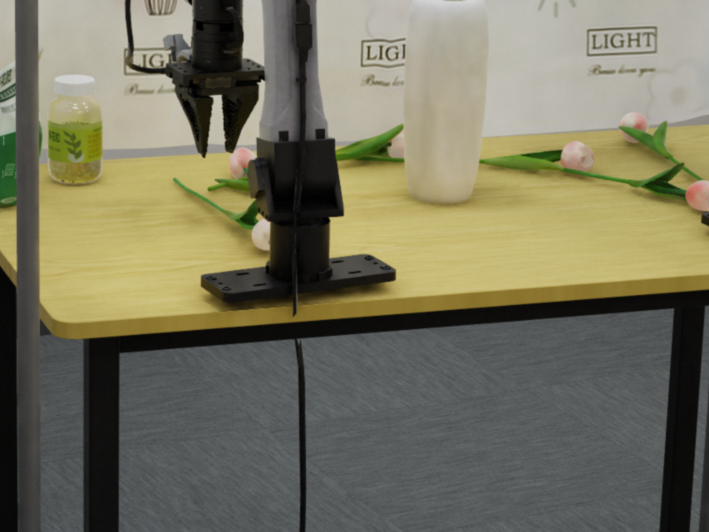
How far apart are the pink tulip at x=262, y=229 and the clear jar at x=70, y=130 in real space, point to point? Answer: I get 0.35m.
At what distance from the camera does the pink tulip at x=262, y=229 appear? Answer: 3.03m.
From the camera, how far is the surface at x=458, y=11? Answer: About 3.18m.
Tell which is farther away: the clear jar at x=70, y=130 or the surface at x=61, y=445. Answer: The surface at x=61, y=445, by depth.
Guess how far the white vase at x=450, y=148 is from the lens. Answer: About 3.22m from the camera.
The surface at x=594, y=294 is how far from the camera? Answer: About 2.98m.
